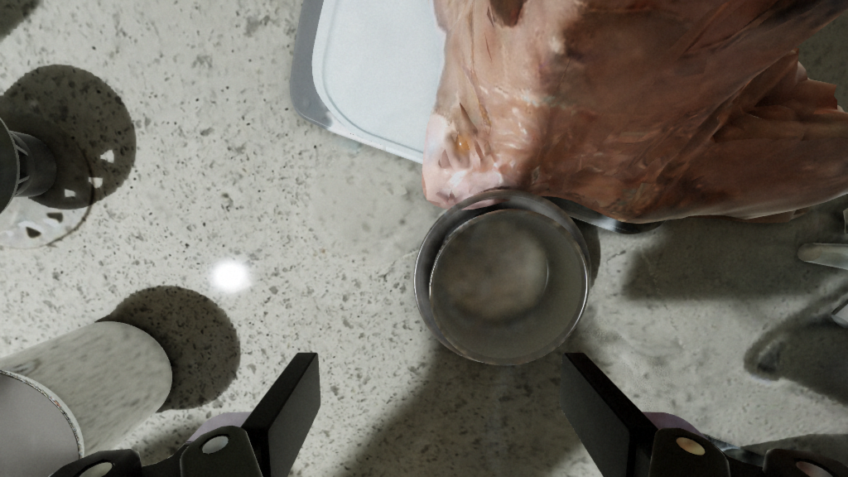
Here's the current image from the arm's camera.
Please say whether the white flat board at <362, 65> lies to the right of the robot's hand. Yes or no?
No.
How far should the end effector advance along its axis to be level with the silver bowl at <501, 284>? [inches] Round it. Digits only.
5
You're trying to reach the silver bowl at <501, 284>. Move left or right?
right
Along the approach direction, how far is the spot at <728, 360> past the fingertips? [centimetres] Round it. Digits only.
14
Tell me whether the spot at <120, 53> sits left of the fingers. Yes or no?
Yes.
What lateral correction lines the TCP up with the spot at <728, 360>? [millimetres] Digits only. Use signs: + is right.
266
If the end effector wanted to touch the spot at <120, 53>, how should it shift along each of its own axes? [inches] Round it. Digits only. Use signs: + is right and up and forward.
-9, 7, 5
